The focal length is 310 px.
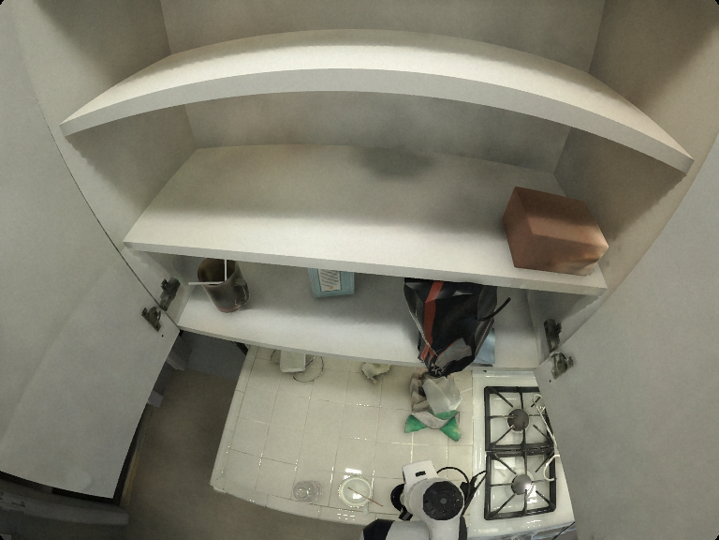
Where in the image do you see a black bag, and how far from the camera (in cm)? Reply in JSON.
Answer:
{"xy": [466, 321], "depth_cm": 38.2}

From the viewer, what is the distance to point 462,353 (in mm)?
428

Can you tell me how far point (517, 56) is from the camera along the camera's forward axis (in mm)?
288

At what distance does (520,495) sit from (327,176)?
1.03m

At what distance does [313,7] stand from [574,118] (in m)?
0.39

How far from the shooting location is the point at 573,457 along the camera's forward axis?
354 millimetres

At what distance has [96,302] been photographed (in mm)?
336

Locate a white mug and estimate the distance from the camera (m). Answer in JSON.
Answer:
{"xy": [365, 485], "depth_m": 0.729}

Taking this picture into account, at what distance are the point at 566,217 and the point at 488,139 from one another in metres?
0.22

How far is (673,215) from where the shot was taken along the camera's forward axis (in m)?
0.20

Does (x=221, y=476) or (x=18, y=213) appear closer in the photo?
(x=18, y=213)

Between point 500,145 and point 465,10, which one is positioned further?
point 500,145

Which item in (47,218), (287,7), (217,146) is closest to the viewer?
(47,218)

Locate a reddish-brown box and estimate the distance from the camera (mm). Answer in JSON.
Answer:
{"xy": [551, 235], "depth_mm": 294}

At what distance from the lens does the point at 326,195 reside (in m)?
0.42

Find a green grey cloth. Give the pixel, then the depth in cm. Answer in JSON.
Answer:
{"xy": [450, 428], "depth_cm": 82.8}

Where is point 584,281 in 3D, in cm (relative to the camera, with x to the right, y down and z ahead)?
(29.5, 1.5, 32.9)

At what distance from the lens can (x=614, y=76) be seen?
0.26 meters

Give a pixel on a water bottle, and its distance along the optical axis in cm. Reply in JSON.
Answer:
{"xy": [306, 488], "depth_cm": 58.6}

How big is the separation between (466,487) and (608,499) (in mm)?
322

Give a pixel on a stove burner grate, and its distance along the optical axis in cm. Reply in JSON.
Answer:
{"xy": [490, 390], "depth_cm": 91.7}

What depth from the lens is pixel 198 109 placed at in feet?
1.56

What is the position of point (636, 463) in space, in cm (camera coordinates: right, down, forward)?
(35.7, 25.0, 22.4)
